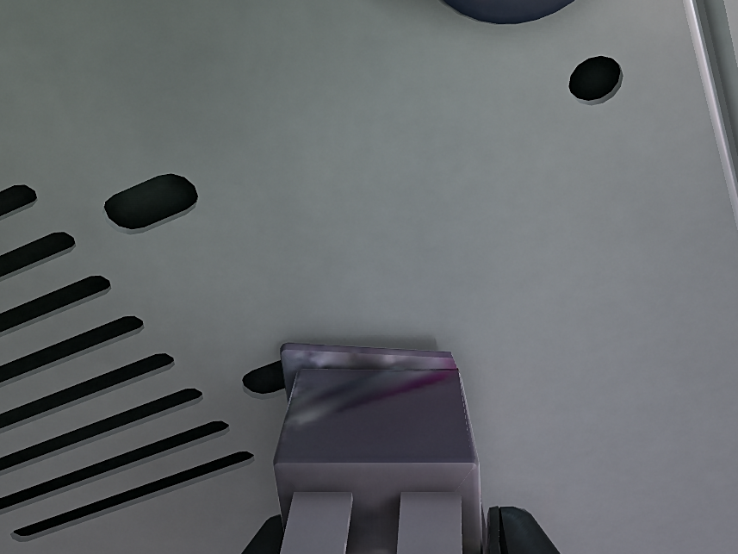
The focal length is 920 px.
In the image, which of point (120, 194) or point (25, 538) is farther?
point (25, 538)

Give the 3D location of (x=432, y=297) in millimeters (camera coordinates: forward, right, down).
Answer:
(96, 7, 2)

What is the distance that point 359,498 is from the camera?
0.276 feet

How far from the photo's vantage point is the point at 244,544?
121 mm

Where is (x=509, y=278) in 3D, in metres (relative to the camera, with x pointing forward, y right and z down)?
(0.095, 0.014, 0.000)

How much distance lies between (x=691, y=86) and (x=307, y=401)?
0.05 m

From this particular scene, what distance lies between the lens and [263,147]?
84 mm

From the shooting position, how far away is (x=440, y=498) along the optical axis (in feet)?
0.27

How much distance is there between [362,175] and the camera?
8.6 cm

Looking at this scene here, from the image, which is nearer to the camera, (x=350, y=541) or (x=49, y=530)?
(x=350, y=541)

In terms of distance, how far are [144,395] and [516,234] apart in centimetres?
4.5

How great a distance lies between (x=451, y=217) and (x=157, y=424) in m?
0.04

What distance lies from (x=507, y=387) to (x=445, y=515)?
0.03 m

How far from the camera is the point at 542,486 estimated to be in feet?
0.38

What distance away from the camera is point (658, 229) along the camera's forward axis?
0.09 metres

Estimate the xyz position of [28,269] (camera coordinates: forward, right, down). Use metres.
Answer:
(0.091, -0.034, -0.001)

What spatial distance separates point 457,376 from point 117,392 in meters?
0.04

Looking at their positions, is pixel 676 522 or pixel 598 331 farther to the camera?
pixel 676 522

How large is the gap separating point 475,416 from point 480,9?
57mm

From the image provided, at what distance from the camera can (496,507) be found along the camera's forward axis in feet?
0.31

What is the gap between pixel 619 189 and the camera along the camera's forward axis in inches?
3.49
